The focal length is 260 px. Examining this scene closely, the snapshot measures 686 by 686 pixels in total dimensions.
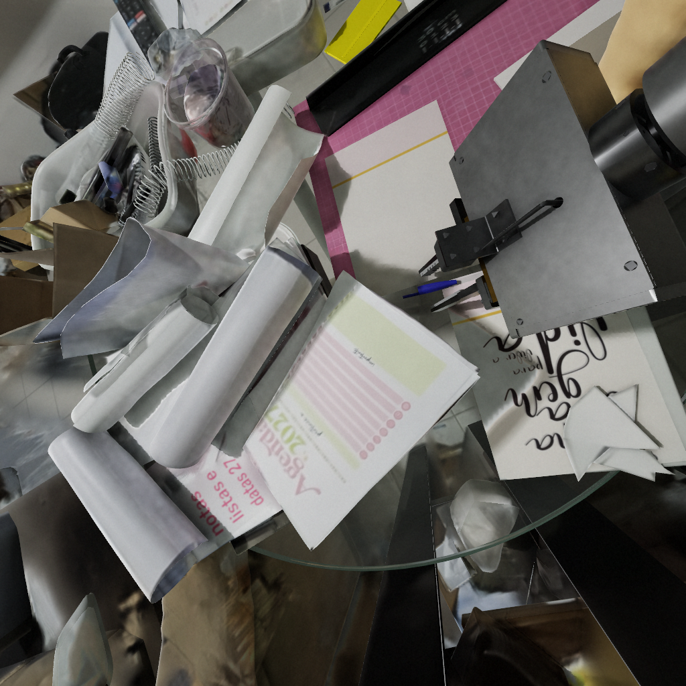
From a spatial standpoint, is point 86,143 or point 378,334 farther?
point 86,143

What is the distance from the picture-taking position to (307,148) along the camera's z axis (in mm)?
361

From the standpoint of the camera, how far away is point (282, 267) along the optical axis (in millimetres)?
214

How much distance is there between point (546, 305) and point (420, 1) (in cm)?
44.3

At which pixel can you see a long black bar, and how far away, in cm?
[339, 108], 35.1 cm

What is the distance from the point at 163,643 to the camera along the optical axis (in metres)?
0.474

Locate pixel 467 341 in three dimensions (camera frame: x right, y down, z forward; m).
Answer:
(0.135, -0.001, 0.282)

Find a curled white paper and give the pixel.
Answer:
(256, 218)

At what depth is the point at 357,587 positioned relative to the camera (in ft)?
3.163

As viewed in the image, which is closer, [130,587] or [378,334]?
[378,334]

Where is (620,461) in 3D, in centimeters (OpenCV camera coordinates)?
(24.9, 10.7, 23.4)

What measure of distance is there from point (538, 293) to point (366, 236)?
21.7 centimetres

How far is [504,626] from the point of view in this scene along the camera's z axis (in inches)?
11.07

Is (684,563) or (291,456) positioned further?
(684,563)

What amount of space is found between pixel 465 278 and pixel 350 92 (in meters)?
0.298

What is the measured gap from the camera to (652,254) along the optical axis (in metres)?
0.120

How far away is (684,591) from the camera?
0.229 meters

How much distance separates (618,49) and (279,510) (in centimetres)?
49.2

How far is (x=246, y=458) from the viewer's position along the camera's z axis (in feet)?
0.912
